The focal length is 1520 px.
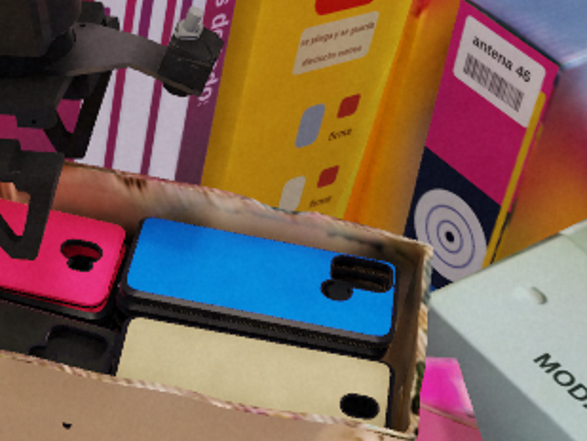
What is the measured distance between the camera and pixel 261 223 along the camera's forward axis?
94.7 centimetres

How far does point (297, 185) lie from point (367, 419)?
0.641 meters

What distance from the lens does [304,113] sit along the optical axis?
1.419 m

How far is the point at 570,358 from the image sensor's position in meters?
1.243

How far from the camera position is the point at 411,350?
896mm

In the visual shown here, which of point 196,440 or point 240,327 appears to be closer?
point 196,440

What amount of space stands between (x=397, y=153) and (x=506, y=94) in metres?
0.210

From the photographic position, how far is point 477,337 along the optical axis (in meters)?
1.242

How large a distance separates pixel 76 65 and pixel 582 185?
822 mm

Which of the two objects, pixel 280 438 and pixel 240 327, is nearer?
pixel 280 438

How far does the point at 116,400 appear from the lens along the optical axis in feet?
2.683

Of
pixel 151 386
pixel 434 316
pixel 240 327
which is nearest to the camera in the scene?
pixel 151 386

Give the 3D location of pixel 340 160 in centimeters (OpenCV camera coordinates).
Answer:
(4.7, -5.9, 150.5)

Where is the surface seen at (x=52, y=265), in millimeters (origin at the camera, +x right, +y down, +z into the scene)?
(-144, 27, 909)

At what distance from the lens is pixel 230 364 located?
87.5cm

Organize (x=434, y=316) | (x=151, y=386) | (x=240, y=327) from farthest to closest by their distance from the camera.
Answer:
(x=434, y=316)
(x=240, y=327)
(x=151, y=386)

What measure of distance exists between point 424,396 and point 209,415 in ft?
0.837

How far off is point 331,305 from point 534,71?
48.8 centimetres

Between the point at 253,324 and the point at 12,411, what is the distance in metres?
0.151

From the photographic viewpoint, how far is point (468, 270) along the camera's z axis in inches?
58.55

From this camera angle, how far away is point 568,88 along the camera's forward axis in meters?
1.333

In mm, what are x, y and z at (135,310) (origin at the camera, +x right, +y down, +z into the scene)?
(-93, 53, 898)

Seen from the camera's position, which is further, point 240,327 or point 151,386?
point 240,327
